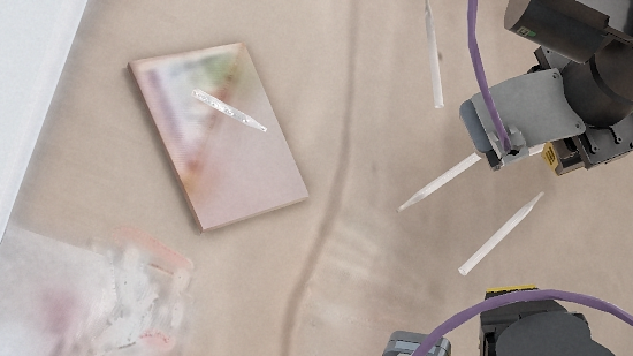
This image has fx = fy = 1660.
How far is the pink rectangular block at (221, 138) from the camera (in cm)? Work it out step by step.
Physical size ≈ 13.8 cm
Opposite edges: (184, 51), (254, 216)
Size in pixels = √((254 - 184)² + (216 - 51)²) = 179 px
Distance = focal length · physical size / size in pixels = 1660 · 13.8 / 179 = 128.0 cm
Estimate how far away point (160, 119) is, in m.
1.229
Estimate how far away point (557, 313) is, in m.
0.987
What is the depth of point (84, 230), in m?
1.194
